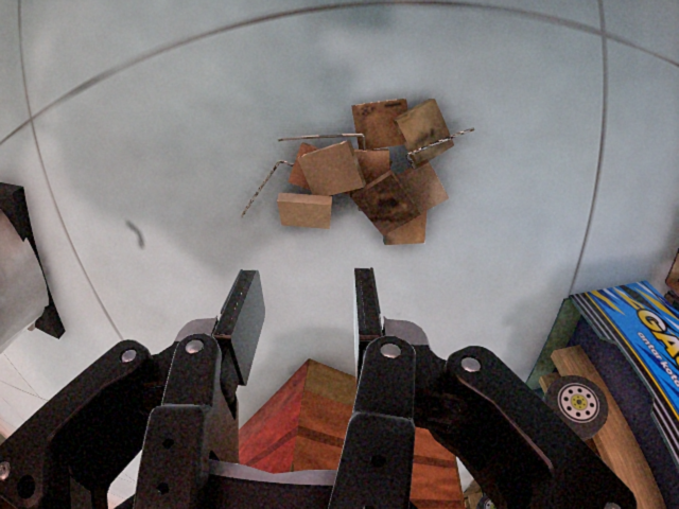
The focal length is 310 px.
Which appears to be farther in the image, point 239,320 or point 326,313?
point 326,313

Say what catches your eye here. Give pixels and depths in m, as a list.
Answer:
- light brown square block (299, 209): 0.162 m

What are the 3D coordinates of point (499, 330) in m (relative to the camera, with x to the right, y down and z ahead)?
(0.130, 0.062, 0.226)

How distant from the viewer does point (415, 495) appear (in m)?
0.178

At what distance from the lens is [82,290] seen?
215 mm

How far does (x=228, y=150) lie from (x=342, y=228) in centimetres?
8.0

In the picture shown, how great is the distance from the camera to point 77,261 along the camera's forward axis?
0.200 metres

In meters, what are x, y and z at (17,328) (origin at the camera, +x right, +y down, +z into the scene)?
(-0.311, 0.071, 0.179)

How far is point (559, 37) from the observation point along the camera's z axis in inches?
4.66

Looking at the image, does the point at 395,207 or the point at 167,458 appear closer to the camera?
the point at 167,458

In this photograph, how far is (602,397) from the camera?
14.1cm

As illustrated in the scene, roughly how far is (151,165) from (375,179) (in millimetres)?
136

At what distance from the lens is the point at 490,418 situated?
0.177 feet

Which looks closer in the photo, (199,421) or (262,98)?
(199,421)

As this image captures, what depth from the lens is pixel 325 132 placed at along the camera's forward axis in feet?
0.512

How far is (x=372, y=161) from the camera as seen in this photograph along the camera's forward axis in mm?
152

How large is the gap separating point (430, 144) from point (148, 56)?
166mm

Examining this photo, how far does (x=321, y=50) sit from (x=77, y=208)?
8.07 inches
